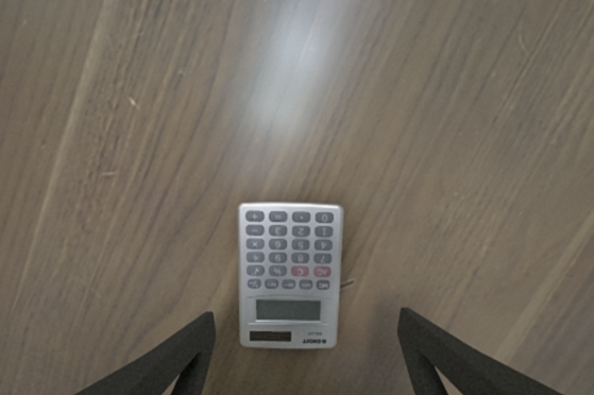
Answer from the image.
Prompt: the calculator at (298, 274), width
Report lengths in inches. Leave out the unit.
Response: 2.2

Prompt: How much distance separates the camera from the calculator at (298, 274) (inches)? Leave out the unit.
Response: 5.3

